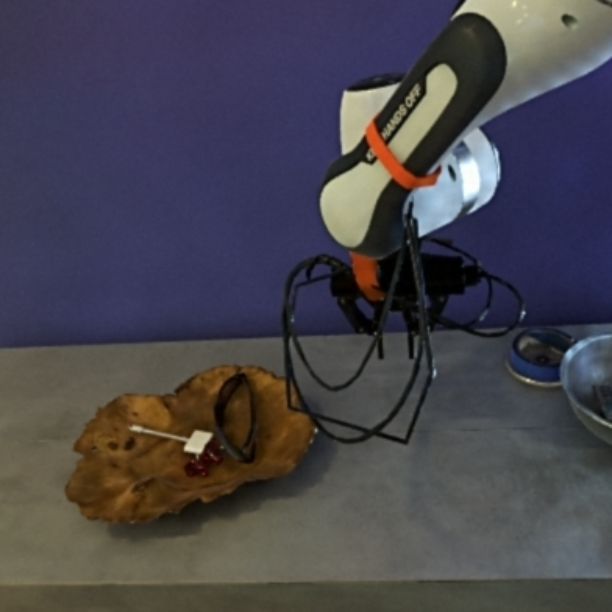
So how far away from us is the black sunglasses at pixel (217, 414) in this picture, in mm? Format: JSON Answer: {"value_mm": 925}
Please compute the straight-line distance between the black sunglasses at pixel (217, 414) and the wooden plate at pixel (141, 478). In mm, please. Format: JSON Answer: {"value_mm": 126}
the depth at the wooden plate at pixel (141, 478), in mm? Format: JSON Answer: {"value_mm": 873}
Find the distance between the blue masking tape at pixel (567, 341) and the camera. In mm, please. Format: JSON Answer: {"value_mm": 985}
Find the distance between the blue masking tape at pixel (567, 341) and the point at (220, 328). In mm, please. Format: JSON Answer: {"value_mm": 545}
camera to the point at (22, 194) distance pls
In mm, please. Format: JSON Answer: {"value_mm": 1018}
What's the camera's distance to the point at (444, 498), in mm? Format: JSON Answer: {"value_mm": 818}
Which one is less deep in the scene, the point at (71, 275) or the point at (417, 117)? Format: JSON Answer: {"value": "point at (417, 117)"}
